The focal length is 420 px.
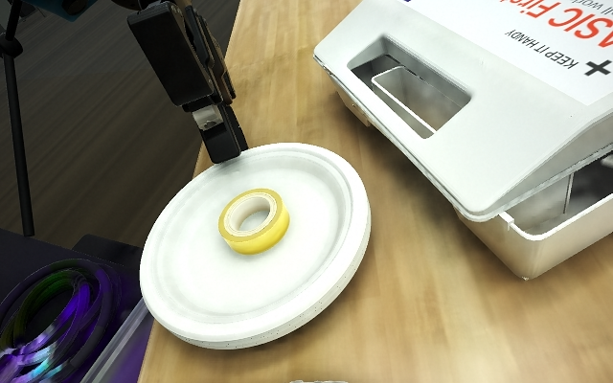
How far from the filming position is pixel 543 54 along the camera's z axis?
0.219m

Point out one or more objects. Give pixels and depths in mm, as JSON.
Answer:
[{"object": "white plate", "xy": [253, 301], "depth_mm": 244}]

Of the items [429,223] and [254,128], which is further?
[254,128]

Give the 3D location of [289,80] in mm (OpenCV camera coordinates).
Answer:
(-17, -112, 427)

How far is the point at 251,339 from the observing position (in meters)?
0.218

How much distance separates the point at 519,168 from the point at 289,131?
21.3cm

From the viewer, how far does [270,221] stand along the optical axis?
0.861ft

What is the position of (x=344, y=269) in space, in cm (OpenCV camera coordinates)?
(2.0, 4.1, 22.5)

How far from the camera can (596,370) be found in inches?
7.07

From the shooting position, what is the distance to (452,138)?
0.222m

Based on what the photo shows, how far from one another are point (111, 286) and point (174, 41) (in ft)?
0.990

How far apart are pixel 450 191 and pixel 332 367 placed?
0.107 metres

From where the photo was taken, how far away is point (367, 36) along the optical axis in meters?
0.317

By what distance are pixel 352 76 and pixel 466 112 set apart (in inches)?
4.08

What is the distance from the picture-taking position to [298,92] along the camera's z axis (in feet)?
1.336

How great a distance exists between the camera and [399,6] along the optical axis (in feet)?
1.028

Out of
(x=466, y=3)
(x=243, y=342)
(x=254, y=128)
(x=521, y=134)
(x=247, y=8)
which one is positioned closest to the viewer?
(x=521, y=134)

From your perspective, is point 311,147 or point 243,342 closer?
point 243,342
